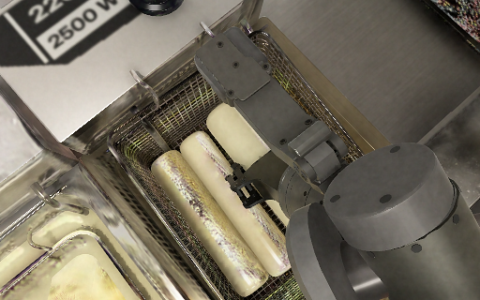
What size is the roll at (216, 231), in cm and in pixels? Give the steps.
Physical size: about 18.3 cm
Endpoints: (161, 154), (257, 289)
Apparent size = sqrt((257 - 161)^2 + (289 - 154)^2) = 166 px
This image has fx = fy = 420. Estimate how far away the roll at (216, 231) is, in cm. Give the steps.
Distance = focal length * physical size / apparent size = 420 * 18.3 / 166 = 46.3 cm
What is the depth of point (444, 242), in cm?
18.2
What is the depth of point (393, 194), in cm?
18.1
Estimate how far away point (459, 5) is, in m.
0.607
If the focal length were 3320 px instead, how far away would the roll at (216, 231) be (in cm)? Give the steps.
Distance = focal length * physical size / apparent size = 3320 * 18.3 / 166 = 366.0 cm
